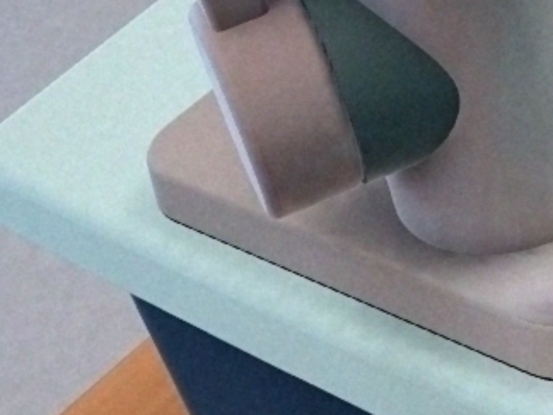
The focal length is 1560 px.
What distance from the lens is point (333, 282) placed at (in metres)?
0.19

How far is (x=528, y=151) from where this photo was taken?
16.7 cm

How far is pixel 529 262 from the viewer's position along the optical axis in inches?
6.83

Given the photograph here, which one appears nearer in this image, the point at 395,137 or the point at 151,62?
the point at 395,137

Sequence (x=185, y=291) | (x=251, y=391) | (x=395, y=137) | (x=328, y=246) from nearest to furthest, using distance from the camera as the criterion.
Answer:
1. (x=395, y=137)
2. (x=328, y=246)
3. (x=185, y=291)
4. (x=251, y=391)

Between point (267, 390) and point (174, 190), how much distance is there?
3.8 centimetres

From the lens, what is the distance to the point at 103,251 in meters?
0.22

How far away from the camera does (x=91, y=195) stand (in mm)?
223

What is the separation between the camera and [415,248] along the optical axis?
181 mm

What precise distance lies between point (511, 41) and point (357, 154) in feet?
0.07

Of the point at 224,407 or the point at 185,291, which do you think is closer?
the point at 185,291

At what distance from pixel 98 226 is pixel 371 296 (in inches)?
1.96

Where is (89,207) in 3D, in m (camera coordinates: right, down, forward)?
(-0.026, 0.000, 0.222)

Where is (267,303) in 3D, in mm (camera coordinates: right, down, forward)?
(-1, 12, 196)

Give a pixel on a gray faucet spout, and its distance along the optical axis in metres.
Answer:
[442, 29], 0.158 metres

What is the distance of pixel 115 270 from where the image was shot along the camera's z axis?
221 mm

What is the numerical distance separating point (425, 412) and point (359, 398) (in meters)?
0.01

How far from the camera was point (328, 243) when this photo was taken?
7.38 inches
